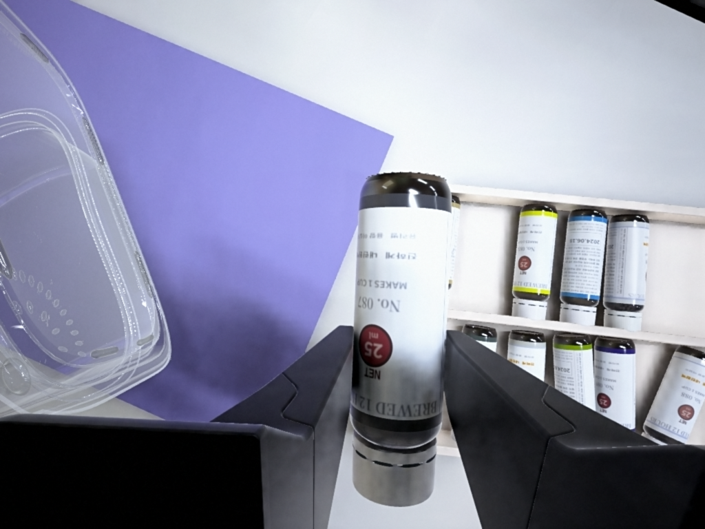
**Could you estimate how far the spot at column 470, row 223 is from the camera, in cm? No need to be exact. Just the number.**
30

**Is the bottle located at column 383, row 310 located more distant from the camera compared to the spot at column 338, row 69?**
no

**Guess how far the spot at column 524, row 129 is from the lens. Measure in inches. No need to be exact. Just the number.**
12

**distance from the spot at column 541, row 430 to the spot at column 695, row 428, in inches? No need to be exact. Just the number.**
13

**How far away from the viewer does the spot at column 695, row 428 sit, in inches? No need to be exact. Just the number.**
12

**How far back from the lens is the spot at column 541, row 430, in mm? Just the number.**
60

